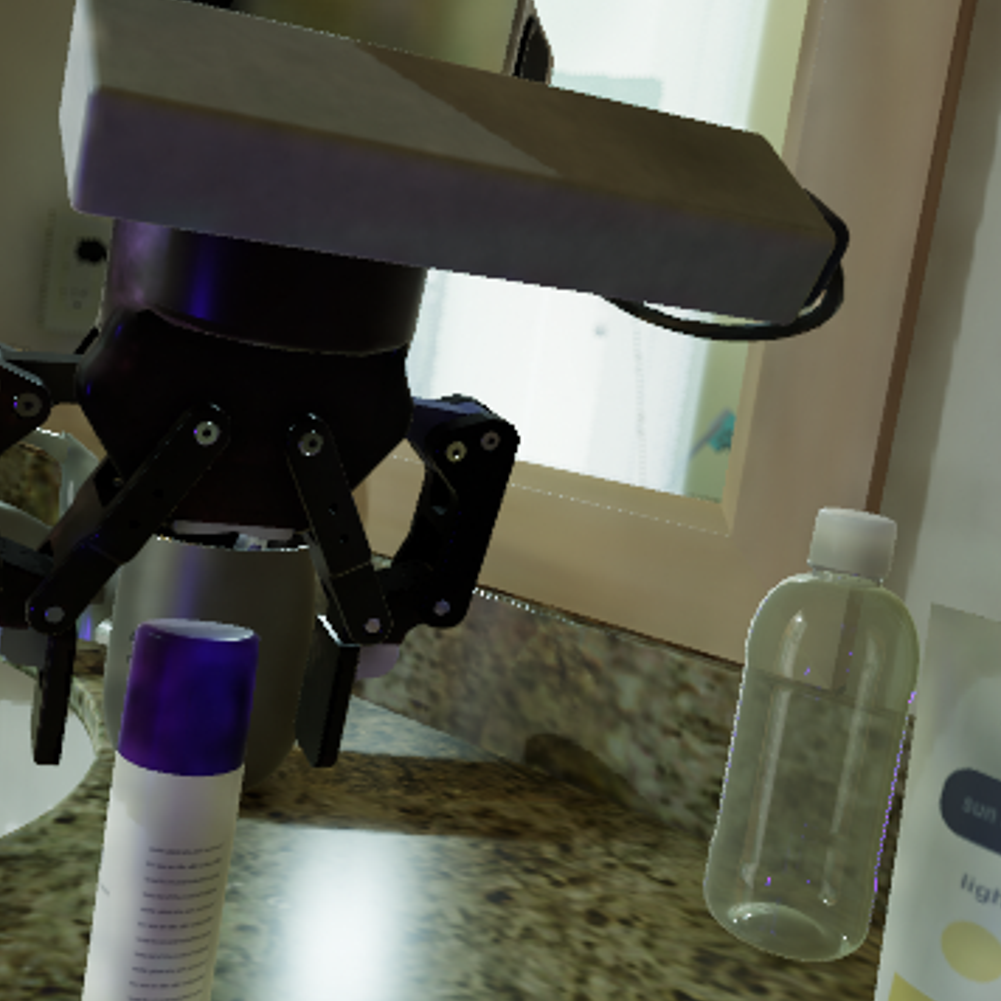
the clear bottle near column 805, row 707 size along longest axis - 13.7 cm.
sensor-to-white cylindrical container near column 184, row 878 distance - 32.2 cm.
